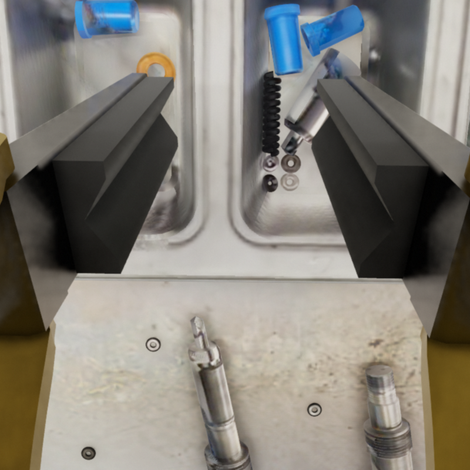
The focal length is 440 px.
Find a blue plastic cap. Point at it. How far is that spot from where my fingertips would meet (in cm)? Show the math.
Where the fingertips would meet: at (245, 112), depth ≈ 12.8 cm
Blue plastic cap: at (281, 46), depth ≈ 16.9 cm
Ahead = object depth - fingertip depth = 16.9 - 12.8 = 4.1 cm
Right of the fingertips ≈ 1.4 cm
Down from the fingertips ≈ -3.7 cm
Total distance = sqrt(ahead^2 + right^2 + down^2) = sqrt(4.1^2 + 1.4^2 + (-3.7)^2) = 5.7 cm
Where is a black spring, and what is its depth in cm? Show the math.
Position in the image: (268, 118)
Edges: (270, 155), (272, 71)
Apparent span = sqrt((272 - 270)^2 + (155 - 71)^2) = 84 px
Physical span ≈ 3.3 cm
Depth = focal length * physical span / apparent span = 440 * 3.3 / 84 = 17.3 cm
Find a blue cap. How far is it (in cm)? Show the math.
Position in the image: (327, 27)
Edges: (326, 15), (339, 41)
Apparent span = sqrt((339 - 326)^2 + (41 - 15)^2) = 29 px
Physical span ≈ 1.1 cm
Depth = focal length * physical span / apparent span = 440 * 1.1 / 29 = 16.7 cm
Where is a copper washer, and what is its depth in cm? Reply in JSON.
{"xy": [154, 55], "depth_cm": 17.9}
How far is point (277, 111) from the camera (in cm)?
17.9
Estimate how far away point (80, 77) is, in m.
0.18
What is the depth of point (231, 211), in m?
0.16
